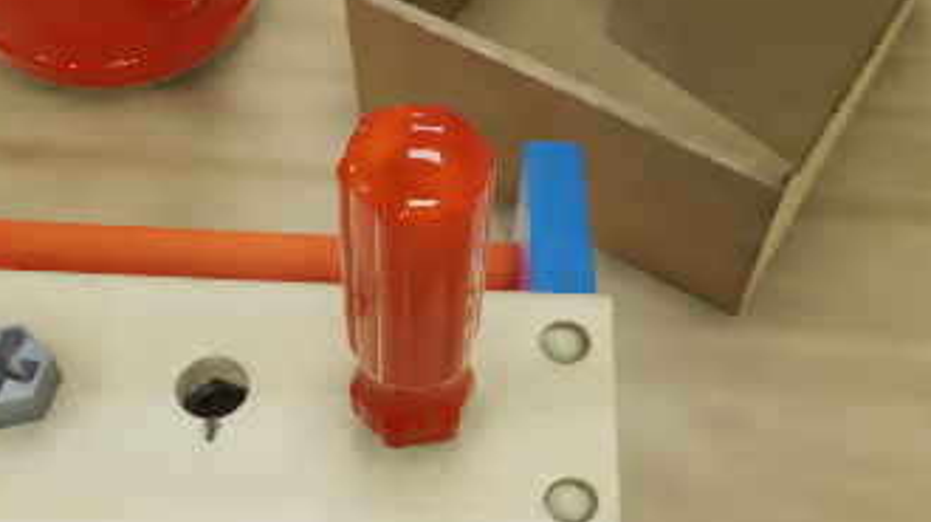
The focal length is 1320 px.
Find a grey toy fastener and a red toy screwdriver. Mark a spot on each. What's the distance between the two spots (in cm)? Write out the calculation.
Grey toy fastener: pixel (12, 382), depth ≈ 25.7 cm
Red toy screwdriver: pixel (416, 365), depth ≈ 23.9 cm
Gap across the image ≈ 8.0 cm
Depth gap = 25.7 − 23.9 = 1.8 cm
Distance = √(gap across the image² + depth gap²) = √(8.0² + 1.8²) = 8.2 cm
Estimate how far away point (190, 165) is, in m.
0.447
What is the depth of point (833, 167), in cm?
46.4
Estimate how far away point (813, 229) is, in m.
0.450
